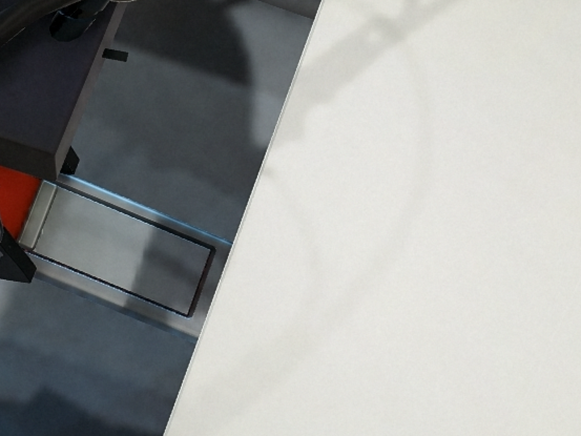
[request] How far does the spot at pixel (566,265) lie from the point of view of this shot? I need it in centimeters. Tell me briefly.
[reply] About 94.9cm from the camera.
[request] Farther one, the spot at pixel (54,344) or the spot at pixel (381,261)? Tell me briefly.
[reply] Farther: the spot at pixel (54,344)
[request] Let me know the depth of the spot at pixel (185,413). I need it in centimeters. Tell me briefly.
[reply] Roughly 91.1cm.
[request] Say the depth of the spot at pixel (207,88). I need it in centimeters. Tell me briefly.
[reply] Looks like 113.6cm.
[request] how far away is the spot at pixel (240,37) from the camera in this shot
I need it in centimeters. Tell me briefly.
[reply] Close to 114.8cm.
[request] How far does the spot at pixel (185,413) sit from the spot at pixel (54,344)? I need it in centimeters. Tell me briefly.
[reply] ~18.6cm
